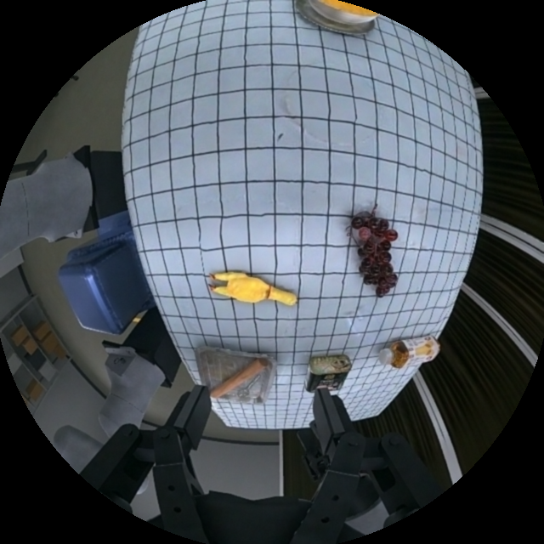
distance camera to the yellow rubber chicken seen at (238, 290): 28.1 centimeters
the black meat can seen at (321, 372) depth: 35.6 centimeters
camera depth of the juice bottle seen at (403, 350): 34.1 centimeters
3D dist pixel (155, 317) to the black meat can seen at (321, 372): 54.2 centimeters
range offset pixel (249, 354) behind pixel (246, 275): 7.3 centimeters
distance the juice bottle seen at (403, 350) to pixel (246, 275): 38.2 centimeters
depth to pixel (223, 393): 43.1 centimeters
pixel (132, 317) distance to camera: 41.3 centimeters
